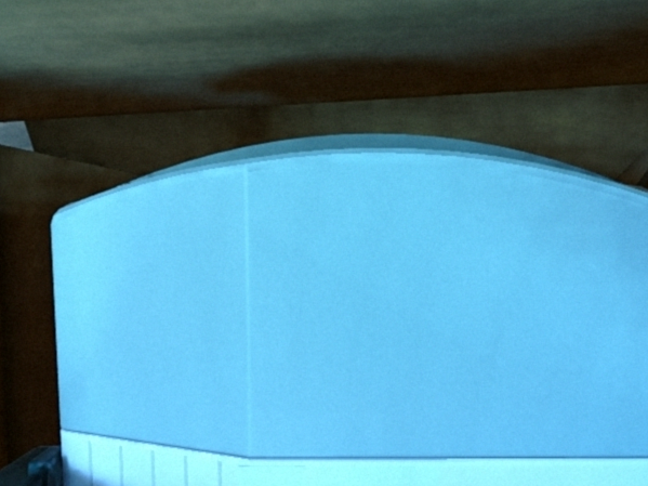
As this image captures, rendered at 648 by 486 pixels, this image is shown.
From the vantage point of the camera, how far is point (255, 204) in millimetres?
78

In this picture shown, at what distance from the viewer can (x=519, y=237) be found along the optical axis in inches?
3.07

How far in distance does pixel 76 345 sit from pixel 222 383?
0.02m

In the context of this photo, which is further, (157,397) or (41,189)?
(41,189)

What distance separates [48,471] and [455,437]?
1.71 inches

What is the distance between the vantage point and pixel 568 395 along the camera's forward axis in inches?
3.13

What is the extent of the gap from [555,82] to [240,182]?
8.5 cm

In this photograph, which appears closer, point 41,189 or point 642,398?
point 642,398

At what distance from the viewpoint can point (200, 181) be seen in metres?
0.08

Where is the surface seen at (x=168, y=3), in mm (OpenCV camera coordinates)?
(-13, -20, 68)

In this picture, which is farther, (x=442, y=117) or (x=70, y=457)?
(x=442, y=117)

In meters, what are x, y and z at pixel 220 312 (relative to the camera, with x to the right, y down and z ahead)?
(-0.010, 0.007, 0.081)

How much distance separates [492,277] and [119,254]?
38mm

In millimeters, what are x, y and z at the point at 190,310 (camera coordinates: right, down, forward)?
(-13, 7, 82)

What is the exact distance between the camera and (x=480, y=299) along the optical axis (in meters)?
0.08

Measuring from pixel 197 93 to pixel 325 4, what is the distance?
64 millimetres

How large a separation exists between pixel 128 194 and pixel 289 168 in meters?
0.02

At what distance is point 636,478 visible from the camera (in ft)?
0.26

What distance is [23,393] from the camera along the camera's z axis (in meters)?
0.16

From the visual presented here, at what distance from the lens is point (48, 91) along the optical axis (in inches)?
4.72

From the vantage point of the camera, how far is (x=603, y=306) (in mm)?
78
